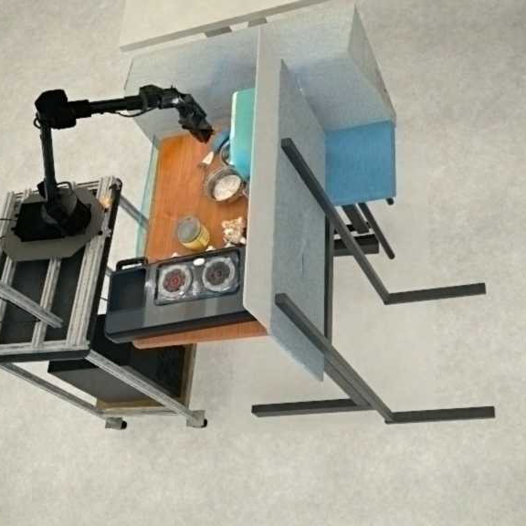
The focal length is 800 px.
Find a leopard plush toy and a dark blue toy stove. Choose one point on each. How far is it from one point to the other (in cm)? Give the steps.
Leopard plush toy: at (237, 230), depth: about 186.8 cm
Dark blue toy stove: at (178, 298), depth: about 182.6 cm
Offset across the image: about 20.5 cm
Depth offset = 186.8 - 182.6 = 4.2 cm
Total distance = sqrt(offset across the image^2 + depth offset^2) = sqrt(20.5^2 + 4.2^2) = 20.9 cm
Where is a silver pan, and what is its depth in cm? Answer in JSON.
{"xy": [217, 185], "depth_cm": 198.1}
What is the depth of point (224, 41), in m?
2.038
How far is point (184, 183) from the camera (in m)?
2.028
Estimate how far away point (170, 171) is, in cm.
206.4
